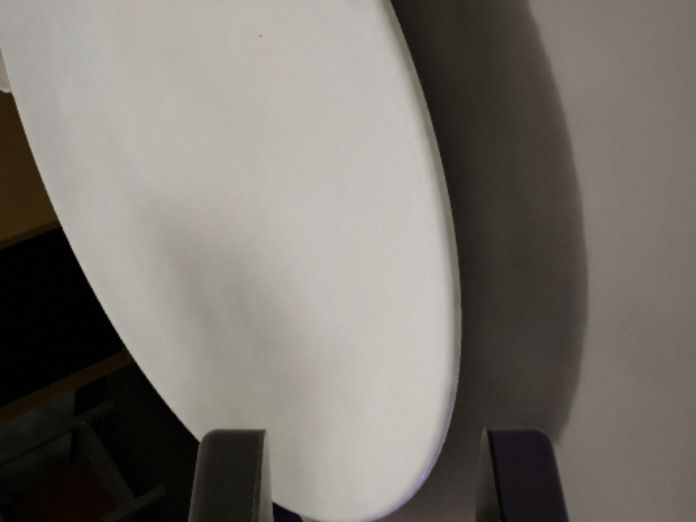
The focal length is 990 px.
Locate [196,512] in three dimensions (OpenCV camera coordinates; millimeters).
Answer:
(-14, 24, 94)

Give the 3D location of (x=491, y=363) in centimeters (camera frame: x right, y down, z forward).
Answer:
(2.0, 1.4, 14.0)

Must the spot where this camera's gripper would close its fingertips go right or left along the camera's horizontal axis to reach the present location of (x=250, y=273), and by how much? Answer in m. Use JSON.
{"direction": "left", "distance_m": 0.021}

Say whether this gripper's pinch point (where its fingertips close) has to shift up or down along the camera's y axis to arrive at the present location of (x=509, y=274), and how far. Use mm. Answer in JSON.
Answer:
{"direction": "up", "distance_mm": 24}

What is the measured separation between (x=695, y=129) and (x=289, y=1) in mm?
58

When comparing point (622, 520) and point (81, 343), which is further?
point (81, 343)

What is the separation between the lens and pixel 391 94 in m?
0.115

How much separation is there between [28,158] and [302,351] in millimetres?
1479

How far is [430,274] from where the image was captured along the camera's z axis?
0.402 feet

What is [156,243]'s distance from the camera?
0.201 metres

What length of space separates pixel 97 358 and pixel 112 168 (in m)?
1.894

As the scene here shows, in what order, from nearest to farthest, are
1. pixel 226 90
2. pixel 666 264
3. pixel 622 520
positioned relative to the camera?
pixel 666 264
pixel 622 520
pixel 226 90

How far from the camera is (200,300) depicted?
0.195 m

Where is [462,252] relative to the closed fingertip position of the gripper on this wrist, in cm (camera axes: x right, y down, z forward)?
(1.2, -2.7, 2.5)

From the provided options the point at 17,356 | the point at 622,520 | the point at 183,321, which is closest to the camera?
the point at 622,520

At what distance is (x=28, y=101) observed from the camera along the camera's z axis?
0.711 feet

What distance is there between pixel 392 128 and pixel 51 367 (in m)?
1.921

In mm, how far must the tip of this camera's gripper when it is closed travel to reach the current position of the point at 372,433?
43

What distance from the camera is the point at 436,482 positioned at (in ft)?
0.540

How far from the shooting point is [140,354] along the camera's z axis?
0.722 feet

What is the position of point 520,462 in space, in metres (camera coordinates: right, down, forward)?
(0.017, 0.020, 0.099)

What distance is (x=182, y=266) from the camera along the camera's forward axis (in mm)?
195

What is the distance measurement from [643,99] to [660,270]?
0.019 m

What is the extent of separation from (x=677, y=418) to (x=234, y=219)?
82 millimetres

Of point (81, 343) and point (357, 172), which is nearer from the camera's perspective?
point (357, 172)

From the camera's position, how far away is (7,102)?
160.3 cm
